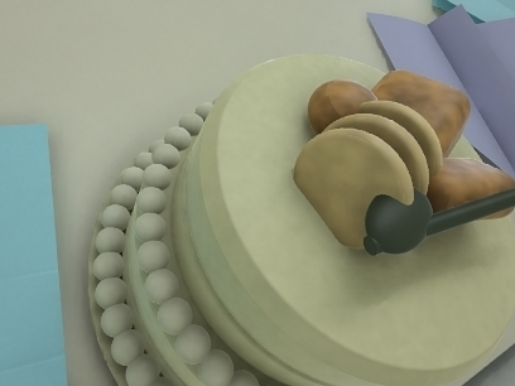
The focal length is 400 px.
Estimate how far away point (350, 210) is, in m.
0.07
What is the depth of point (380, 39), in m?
0.23
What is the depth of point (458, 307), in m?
0.07
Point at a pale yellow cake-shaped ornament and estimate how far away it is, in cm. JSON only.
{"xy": [294, 213], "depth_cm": 7.3}
